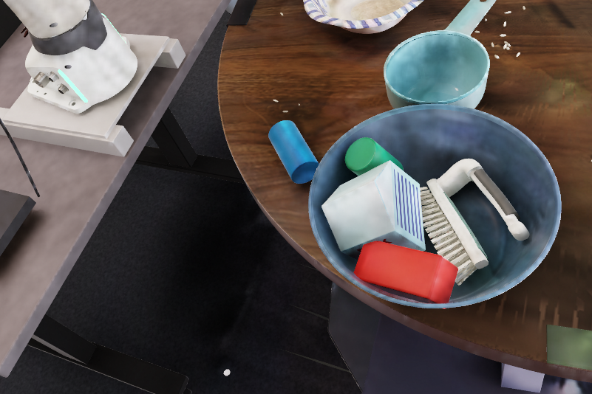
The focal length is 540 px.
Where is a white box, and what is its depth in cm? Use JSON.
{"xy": [381, 199], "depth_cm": 38.0}
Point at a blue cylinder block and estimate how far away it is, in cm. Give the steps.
Position in the image: (305, 167)
Endpoints: (277, 122), (310, 180)
Size in the image = sqrt((310 - 277)^2 + (180 - 122)^2) = 67 px
Real size: about 6.6 cm
Depth = focal length * real size / size in the image = 540 * 6.6 / 67 = 53.2 cm
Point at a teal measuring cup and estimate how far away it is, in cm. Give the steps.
Position in the image: (458, 80)
Endpoints: (391, 50), (486, 50)
Size in the image = 486 - 391 = 95 px
Real size: about 8.2 cm
Depth = focal length * real size / size in the image = 540 * 8.2 / 95 = 46.6 cm
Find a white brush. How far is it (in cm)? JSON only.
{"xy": [447, 241], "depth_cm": 39.8}
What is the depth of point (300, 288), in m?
1.632
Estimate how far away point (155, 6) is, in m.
1.190
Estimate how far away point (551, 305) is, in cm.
39.1
